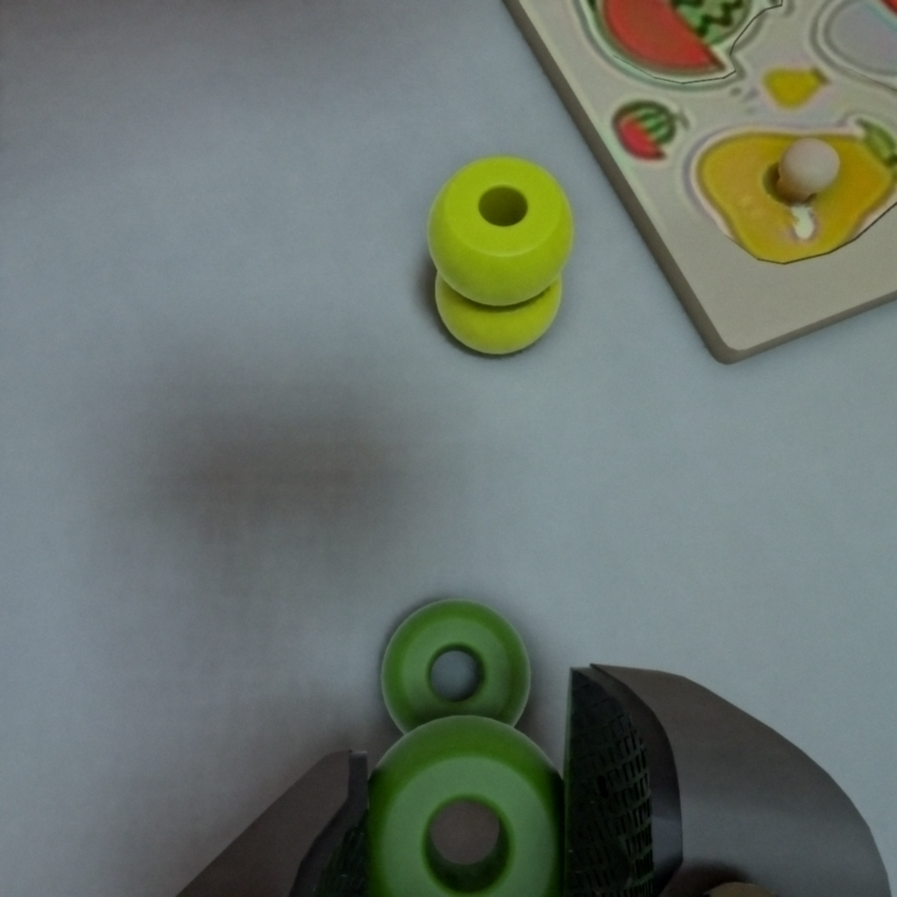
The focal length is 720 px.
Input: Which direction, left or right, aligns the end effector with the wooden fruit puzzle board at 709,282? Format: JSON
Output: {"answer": "right"}
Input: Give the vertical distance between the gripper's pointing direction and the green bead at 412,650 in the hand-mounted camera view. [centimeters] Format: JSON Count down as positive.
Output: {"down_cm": -0.5}
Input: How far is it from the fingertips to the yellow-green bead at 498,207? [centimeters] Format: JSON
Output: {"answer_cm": 11.5}
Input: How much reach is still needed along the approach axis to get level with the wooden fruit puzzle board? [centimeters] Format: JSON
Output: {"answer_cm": 8.6}
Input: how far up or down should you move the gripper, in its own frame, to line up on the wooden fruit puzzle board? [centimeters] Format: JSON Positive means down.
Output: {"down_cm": -7.7}
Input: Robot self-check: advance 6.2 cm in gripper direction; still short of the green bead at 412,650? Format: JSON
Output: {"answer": false}
